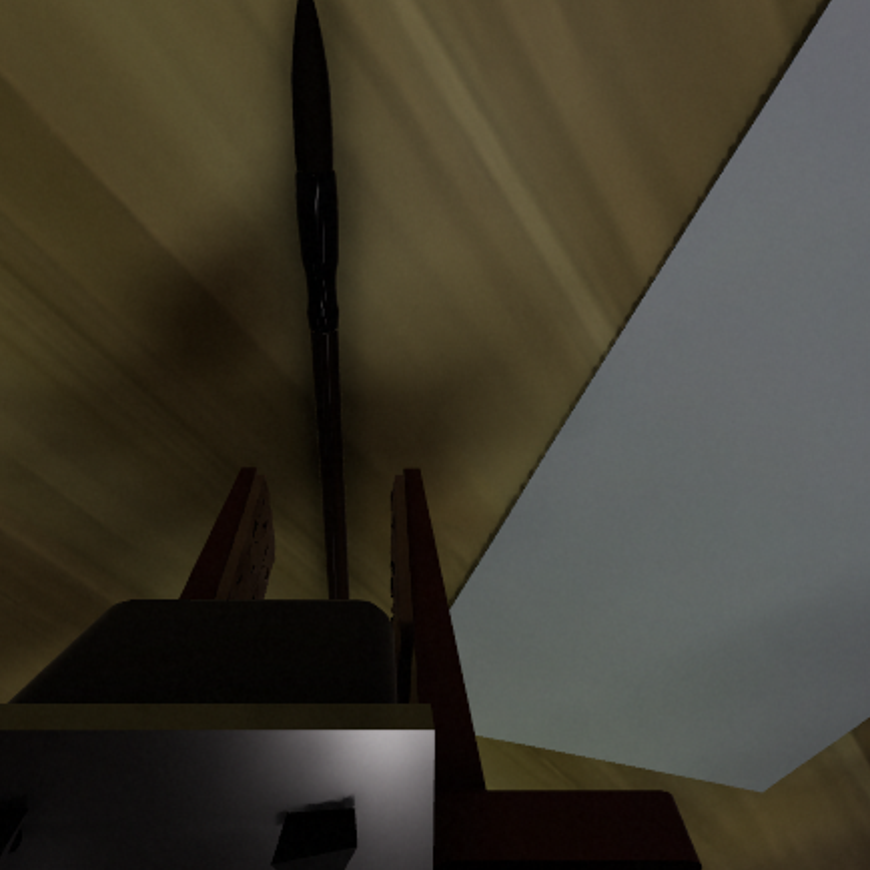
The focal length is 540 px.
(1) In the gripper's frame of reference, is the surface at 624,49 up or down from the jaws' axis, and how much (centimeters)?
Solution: up 9.0
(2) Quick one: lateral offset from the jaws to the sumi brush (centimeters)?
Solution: left 0.5
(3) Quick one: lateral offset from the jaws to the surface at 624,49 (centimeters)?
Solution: right 6.5
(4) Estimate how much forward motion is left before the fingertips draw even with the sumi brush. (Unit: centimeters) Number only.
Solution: 3.9
